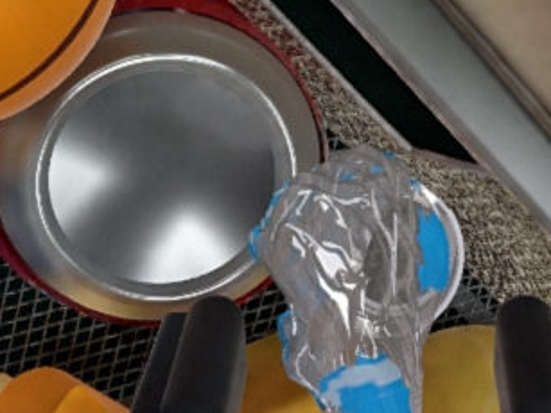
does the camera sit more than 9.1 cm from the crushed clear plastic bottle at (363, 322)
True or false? True
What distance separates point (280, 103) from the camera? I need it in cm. 20.1 cm, roughly.
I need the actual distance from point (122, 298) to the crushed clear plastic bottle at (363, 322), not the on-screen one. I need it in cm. 4.8 cm or so.
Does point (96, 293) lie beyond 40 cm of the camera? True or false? False
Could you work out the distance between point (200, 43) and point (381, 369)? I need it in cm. Roughly 6.2 cm in a straight line.
